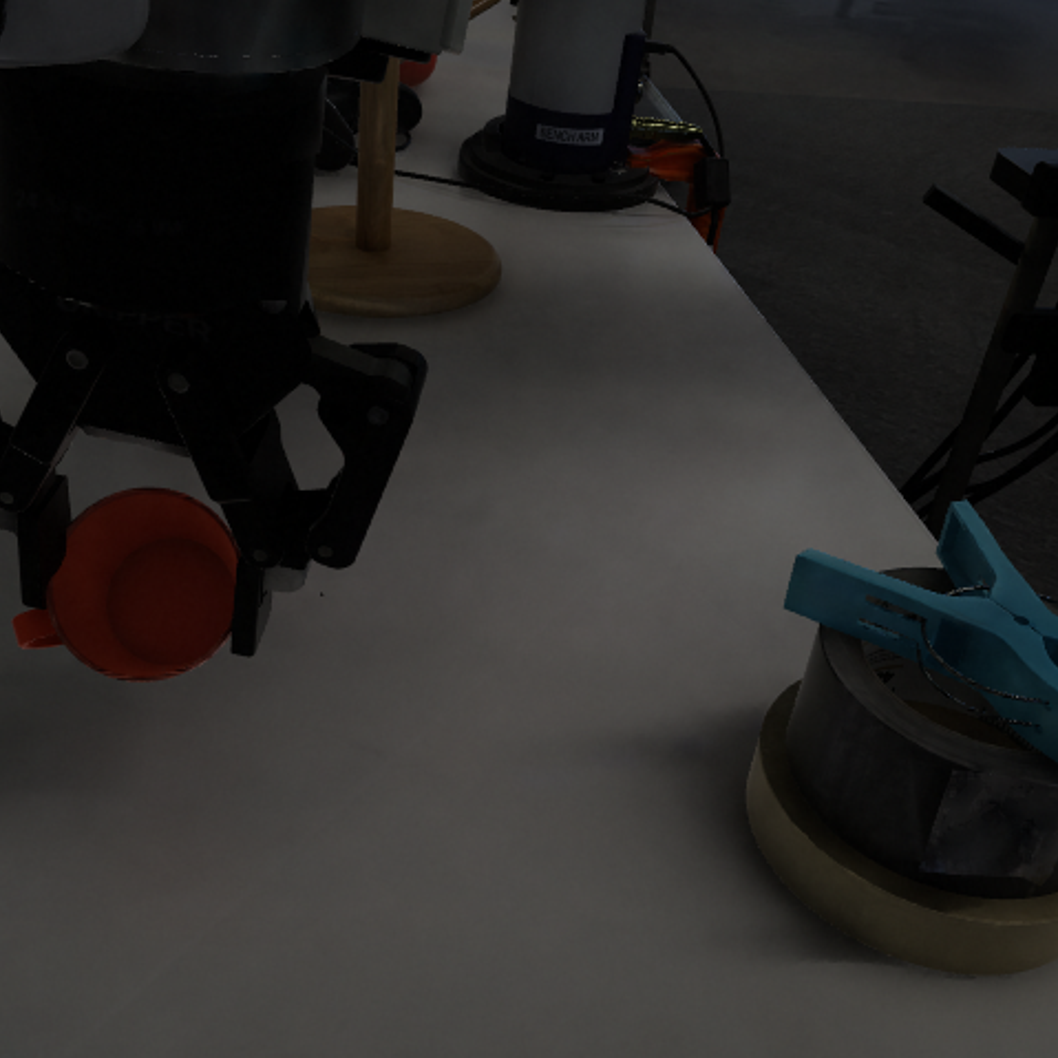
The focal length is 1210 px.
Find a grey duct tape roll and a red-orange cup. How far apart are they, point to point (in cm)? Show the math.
Grey duct tape roll: at (942, 833), depth: about 33.8 cm
Red-orange cup: at (144, 548), depth: about 40.3 cm
Gap in the image plane: about 25.2 cm
Depth gap = 40.3 - 33.8 = 6.5 cm
Total distance = sqrt(gap in the image plane^2 + depth gap^2) = sqrt(25.2^2 + 6.5^2) = 26.0 cm
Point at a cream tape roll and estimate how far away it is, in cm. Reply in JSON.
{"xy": [966, 928], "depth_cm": 35.5}
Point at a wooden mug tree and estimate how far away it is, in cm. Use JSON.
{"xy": [352, 277], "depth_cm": 73.7}
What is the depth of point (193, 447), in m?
0.308
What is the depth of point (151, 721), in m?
0.429
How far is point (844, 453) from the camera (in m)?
0.633
